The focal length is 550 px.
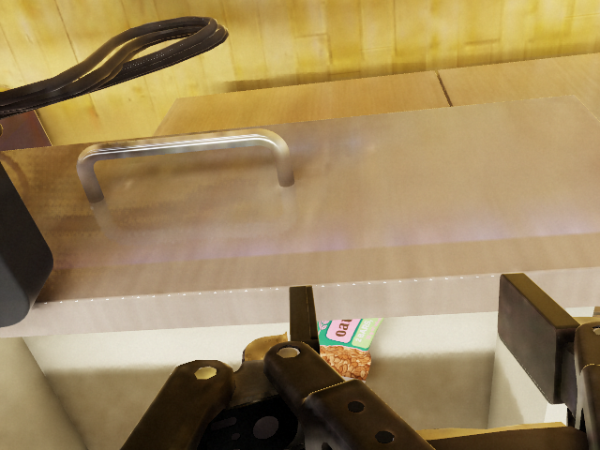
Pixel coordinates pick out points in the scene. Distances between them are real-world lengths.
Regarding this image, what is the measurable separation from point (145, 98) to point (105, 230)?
84.5 centimetres

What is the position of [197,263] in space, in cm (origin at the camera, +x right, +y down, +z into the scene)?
(-4.3, 1.6, 22.6)

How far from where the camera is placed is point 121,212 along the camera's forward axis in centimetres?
27.0

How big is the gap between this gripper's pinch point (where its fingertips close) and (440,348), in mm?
237

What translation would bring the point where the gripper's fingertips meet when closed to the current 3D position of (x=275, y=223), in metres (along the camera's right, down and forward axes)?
(-0.044, -0.026, 0.070)

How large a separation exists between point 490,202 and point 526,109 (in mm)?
99

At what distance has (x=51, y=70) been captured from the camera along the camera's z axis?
1020 mm

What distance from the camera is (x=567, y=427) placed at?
98 millimetres

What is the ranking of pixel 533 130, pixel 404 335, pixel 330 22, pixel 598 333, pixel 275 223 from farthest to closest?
1. pixel 330 22
2. pixel 404 335
3. pixel 533 130
4. pixel 275 223
5. pixel 598 333

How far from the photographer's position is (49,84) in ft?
0.78

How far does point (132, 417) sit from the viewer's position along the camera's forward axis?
18.12 inches

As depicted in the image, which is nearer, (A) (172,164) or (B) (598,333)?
(B) (598,333)

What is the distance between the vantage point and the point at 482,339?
384 millimetres

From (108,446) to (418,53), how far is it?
788mm

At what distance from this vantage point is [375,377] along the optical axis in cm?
41.3

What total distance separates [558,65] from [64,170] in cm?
75.3

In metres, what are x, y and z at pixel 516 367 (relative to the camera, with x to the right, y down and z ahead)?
(0.132, 0.088, 0.334)

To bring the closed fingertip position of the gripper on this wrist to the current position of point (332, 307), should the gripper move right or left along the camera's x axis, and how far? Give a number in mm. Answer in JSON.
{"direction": "left", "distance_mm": 20}

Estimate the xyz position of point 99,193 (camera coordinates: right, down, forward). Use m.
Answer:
(-0.103, -0.016, 0.281)

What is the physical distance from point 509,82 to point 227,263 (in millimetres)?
690

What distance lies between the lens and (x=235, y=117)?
0.81 m

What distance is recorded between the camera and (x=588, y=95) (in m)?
0.72

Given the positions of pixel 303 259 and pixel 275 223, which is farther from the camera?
pixel 275 223

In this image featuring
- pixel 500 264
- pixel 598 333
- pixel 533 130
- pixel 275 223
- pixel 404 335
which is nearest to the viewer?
pixel 598 333

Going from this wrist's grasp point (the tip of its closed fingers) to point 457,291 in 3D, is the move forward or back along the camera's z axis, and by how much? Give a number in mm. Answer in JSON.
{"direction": "forward", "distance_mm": 29}

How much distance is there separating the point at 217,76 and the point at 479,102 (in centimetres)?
48.8

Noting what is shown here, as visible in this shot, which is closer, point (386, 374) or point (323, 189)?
point (323, 189)
